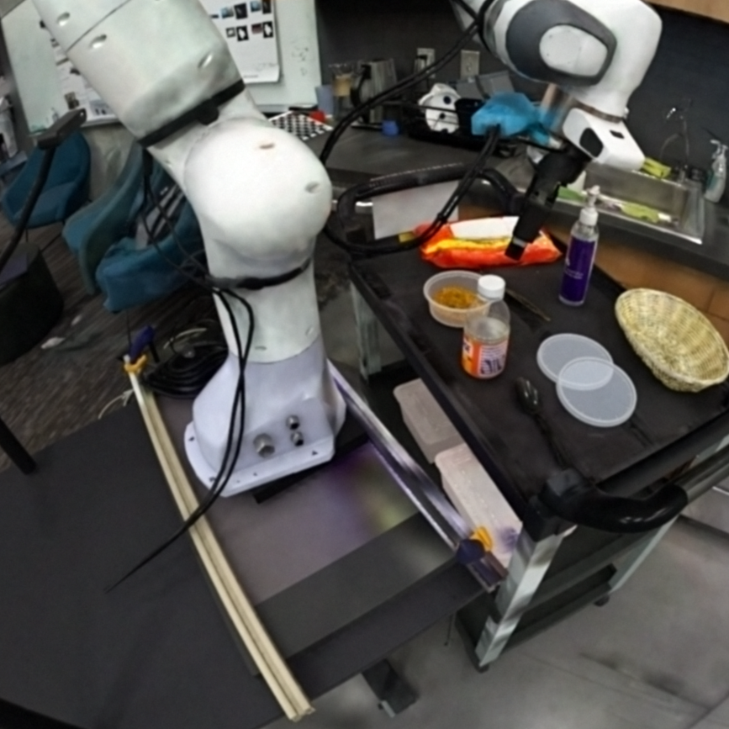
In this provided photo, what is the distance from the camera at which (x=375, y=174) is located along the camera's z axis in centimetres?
121.7

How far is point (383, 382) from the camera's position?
1179 millimetres

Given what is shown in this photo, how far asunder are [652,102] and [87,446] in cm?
168.4

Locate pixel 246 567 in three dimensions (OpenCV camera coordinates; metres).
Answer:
(-0.141, 0.234, 0.532)

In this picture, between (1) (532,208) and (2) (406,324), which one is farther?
(2) (406,324)

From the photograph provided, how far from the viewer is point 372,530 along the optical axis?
1.823ft

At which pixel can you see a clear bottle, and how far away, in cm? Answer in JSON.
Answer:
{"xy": [486, 335], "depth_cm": 62.6}

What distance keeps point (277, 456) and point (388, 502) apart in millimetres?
148

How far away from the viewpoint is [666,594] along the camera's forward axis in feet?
3.685

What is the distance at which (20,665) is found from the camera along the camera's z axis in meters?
0.451

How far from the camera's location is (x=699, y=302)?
0.938 metres

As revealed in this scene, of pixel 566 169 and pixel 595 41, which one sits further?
pixel 566 169

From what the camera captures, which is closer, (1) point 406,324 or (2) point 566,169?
(2) point 566,169

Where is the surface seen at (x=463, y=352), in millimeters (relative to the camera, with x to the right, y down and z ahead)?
(138, -17, 679)

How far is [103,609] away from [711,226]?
1.417 meters

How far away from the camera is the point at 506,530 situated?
2.486 feet

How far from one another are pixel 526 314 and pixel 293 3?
186.6 cm

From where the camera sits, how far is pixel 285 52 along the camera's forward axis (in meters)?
1.930
